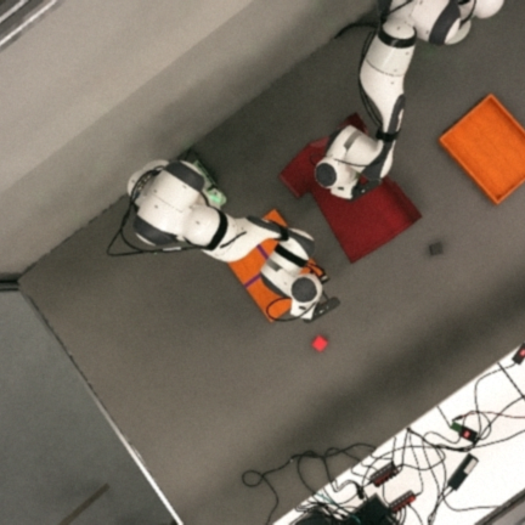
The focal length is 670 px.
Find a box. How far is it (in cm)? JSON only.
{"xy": [491, 128], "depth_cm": 223.7}
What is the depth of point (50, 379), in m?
3.108
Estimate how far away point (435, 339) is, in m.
2.242
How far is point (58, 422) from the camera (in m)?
3.101
